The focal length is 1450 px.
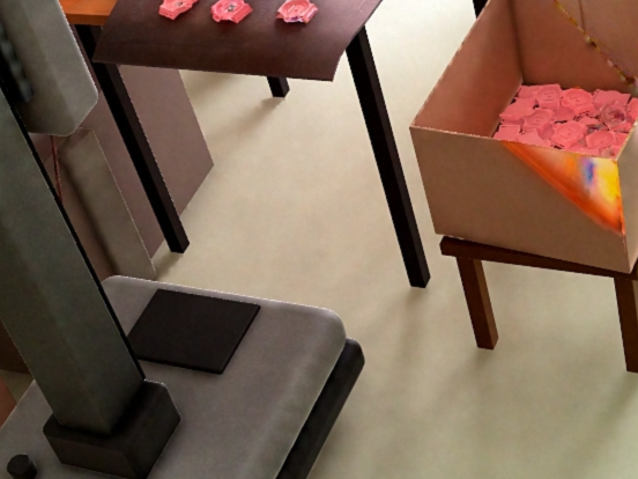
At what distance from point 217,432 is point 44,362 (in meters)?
0.299

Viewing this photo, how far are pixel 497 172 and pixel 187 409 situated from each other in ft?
1.965

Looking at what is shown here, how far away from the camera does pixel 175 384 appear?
2284 millimetres

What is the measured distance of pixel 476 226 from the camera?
223.6 cm

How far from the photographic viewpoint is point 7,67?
1798 millimetres

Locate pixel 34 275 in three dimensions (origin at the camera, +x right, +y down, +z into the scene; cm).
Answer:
(-37.2, 4.8, 190.1)

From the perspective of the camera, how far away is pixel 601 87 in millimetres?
2435

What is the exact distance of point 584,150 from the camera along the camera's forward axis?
2.302m

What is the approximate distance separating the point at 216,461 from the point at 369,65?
2.146 feet

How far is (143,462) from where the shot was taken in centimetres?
214.1

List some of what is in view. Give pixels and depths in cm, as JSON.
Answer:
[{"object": "brown cardboard box", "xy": [611, 51], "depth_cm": 237.0}]

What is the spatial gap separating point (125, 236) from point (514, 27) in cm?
81.3

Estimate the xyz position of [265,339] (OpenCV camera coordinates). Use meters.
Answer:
(-0.086, 0.159, 2.308)

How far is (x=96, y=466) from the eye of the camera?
2174mm

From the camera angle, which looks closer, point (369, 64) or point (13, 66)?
point (13, 66)

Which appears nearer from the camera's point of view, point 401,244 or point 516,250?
point 516,250

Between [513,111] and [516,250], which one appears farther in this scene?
[513,111]

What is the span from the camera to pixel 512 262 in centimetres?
224.1
